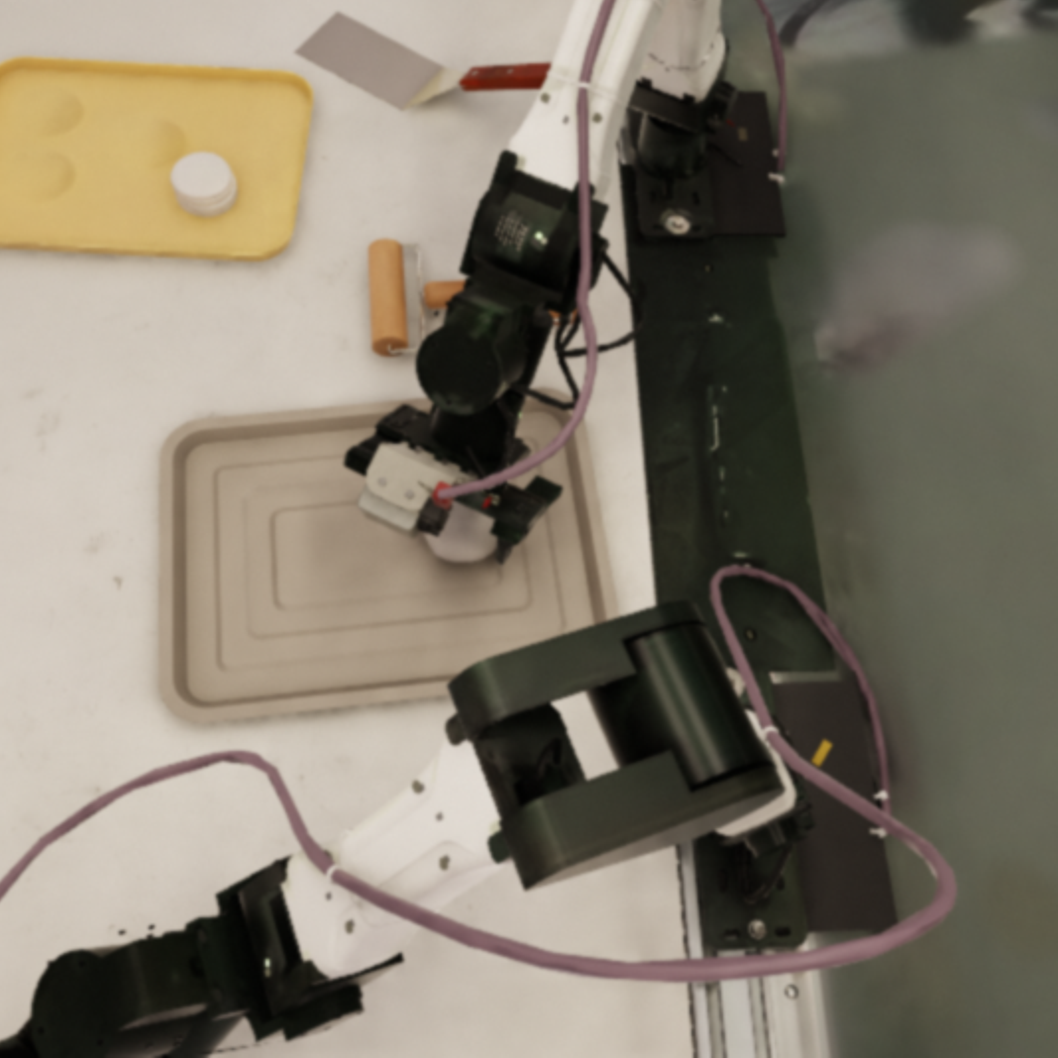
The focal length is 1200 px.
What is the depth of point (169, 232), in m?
1.090
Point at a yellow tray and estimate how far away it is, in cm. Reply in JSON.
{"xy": [26, 175], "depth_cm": 111.2}
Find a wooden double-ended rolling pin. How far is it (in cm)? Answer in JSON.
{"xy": [387, 306], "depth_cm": 103.2}
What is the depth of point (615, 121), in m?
0.760
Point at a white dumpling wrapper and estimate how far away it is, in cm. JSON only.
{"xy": [197, 179], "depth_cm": 108.5}
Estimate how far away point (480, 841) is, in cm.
49.8
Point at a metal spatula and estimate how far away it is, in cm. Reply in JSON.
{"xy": [401, 80], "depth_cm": 119.2}
